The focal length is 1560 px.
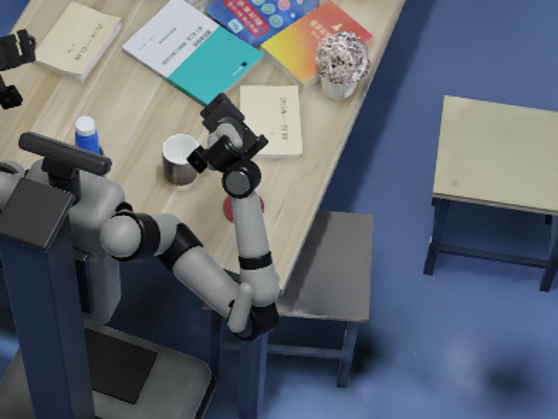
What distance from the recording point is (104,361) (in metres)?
3.83

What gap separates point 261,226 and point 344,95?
758mm

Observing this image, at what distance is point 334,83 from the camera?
354.4 cm

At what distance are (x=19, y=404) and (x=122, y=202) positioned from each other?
0.93m

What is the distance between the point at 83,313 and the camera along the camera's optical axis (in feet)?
10.84

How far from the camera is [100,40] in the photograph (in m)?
3.66

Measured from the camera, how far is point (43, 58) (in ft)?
11.93

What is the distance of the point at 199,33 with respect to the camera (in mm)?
3701

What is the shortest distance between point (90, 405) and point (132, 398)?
0.24m

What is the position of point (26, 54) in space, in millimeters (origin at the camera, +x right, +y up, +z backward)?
(-507, 310, -3131)

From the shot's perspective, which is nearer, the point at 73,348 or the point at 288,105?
the point at 73,348

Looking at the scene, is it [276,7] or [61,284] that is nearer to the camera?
[61,284]

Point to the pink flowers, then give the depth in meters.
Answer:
[351, 56], 3.508 meters

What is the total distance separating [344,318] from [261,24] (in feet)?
2.38

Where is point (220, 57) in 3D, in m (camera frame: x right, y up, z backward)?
(-0.137, 0.357, -3.665)

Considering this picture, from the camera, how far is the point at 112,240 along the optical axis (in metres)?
2.95

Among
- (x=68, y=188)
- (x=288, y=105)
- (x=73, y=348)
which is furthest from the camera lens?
(x=288, y=105)

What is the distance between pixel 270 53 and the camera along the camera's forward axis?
3663 millimetres

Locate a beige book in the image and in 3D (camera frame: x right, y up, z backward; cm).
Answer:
[63, 49], at (-50.5, 37.6, -365.5)
